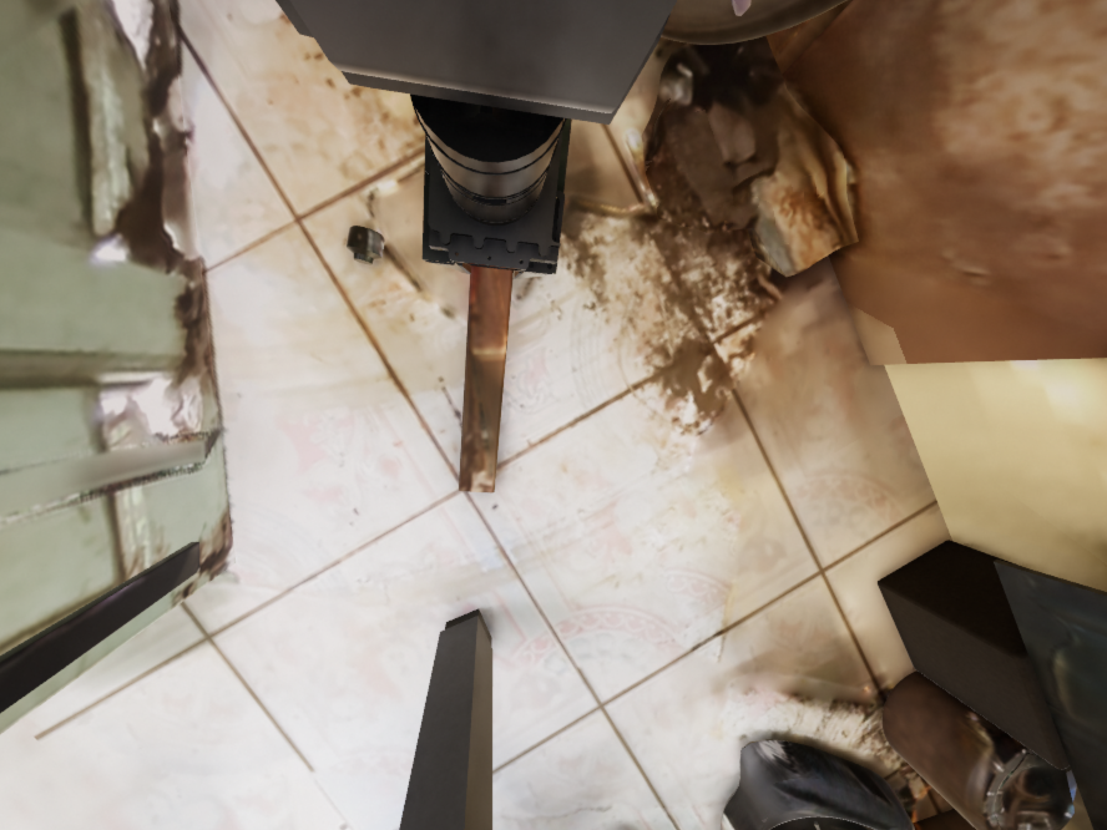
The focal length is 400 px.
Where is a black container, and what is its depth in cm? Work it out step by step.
Pixel: (800, 801)
Endpoints: (722, 817), (908, 817)
Apparent size = 908 - 722 = 186 px
Real size ~ 21.4 cm
Distance from the camera = focal length * real size / apparent size = 400 * 21.4 / 186 = 46.0 cm
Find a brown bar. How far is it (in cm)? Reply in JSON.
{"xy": [476, 453], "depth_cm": 38.3}
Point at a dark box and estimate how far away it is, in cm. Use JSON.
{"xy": [956, 586], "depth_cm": 42.2}
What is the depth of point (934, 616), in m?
0.41
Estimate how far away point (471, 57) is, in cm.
8.2
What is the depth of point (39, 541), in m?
0.23
